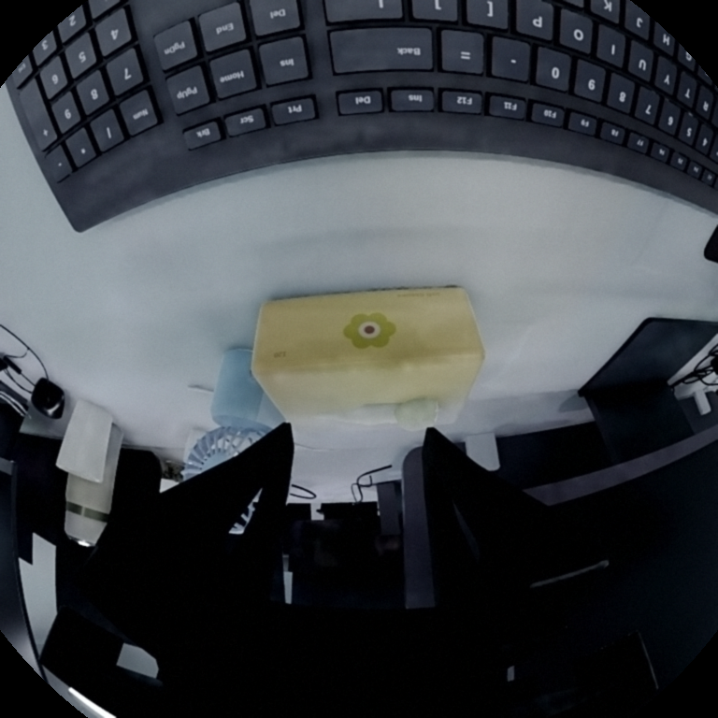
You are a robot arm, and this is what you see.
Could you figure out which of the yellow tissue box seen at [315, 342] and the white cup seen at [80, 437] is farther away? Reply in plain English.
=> The white cup is the more distant one.
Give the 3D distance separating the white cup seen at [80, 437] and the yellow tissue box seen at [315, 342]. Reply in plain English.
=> About 372 mm apart.
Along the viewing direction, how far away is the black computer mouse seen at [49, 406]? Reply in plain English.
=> Approximately 270 mm.
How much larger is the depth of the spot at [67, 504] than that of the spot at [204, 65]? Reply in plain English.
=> By about 219 mm.
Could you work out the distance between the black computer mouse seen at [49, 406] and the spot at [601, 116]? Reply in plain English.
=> Somewhere around 587 mm.
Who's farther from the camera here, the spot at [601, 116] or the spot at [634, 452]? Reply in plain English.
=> The spot at [634, 452] is the more distant one.
